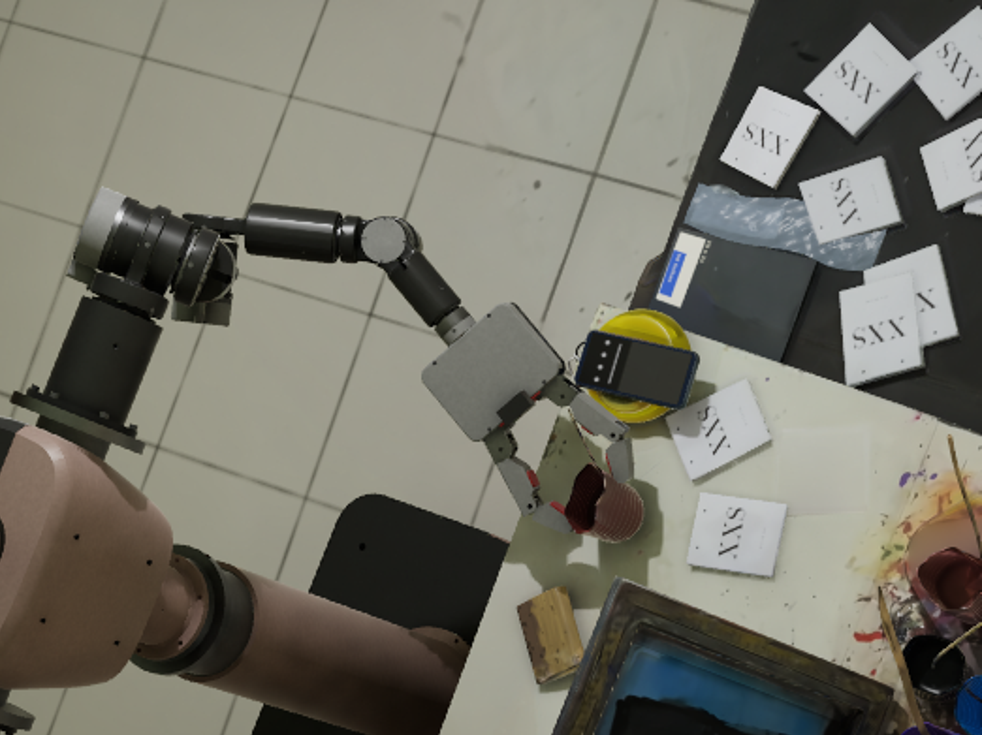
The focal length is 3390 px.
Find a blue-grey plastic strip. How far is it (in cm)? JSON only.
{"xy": [732, 217], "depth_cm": 425.6}
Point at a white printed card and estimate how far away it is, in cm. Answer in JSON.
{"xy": [862, 100], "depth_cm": 420.8}
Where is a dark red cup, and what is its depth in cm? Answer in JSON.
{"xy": [608, 510], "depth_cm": 407.1}
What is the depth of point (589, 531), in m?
4.056
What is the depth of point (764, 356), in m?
4.194
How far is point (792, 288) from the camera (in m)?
4.197
